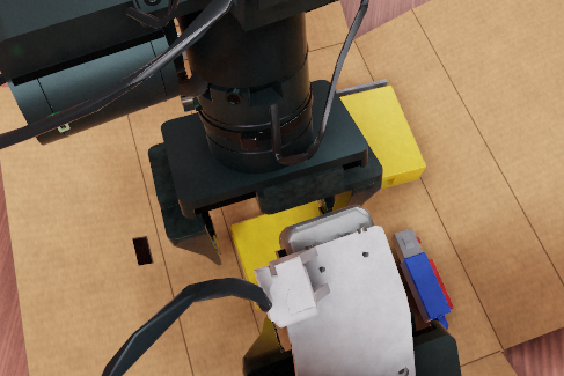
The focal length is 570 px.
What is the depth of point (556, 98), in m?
0.41
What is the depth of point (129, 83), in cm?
15.4
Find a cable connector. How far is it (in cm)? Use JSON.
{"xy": [414, 262], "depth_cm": 38.0}
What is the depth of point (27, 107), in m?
0.20
